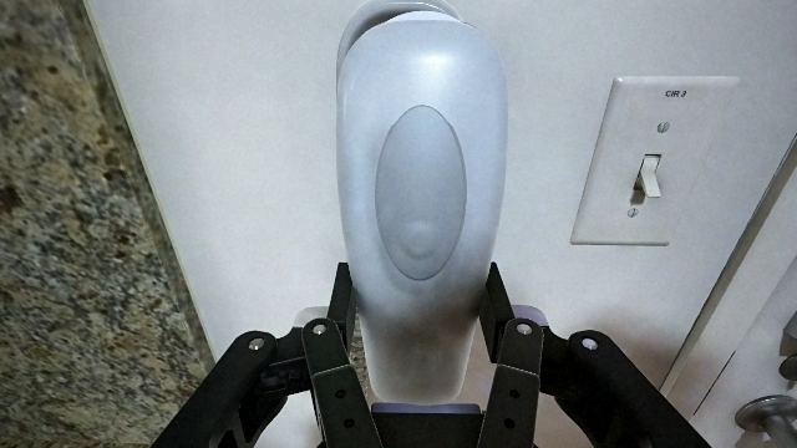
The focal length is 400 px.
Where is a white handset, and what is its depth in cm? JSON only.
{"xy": [426, 102], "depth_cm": 11.6}
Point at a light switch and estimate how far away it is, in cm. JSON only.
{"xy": [669, 128], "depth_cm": 24.1}
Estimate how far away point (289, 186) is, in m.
0.275
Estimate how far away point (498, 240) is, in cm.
29.3
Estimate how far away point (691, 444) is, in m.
0.096
